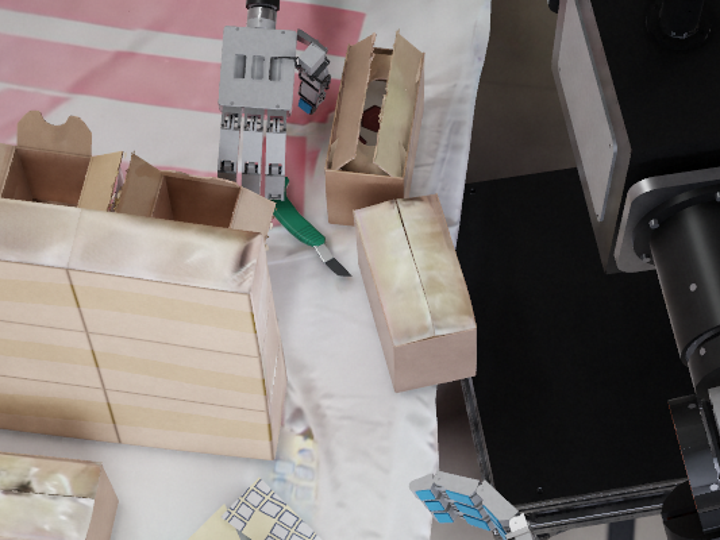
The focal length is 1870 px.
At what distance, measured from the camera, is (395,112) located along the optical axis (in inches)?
100.66

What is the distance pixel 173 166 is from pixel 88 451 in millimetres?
454

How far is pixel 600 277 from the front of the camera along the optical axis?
8.962 ft

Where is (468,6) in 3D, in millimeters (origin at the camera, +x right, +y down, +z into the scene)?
(164, -400, 2842)

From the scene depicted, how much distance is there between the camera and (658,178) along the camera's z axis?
1.992 m

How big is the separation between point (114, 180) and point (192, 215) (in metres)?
0.160

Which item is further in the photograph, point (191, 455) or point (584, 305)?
point (584, 305)

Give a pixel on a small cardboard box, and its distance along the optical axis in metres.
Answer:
(389, 155), 2.529 metres

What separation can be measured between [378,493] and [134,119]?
0.687 m

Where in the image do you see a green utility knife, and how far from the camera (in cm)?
(283, 216), 265.2 cm

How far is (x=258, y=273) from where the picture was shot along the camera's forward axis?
2167mm

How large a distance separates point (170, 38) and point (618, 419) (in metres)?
0.875

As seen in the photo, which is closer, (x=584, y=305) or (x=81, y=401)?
(x=81, y=401)

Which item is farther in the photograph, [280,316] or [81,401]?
[280,316]

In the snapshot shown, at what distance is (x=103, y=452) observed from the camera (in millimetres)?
2502

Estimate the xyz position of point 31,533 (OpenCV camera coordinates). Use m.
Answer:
(-0.402, 0.323, 2.294)

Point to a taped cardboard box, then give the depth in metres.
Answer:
(387, 245), 2.473 metres

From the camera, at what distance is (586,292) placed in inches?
107.11

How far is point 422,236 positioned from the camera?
8.116ft

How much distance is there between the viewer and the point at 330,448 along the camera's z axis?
250.0 centimetres
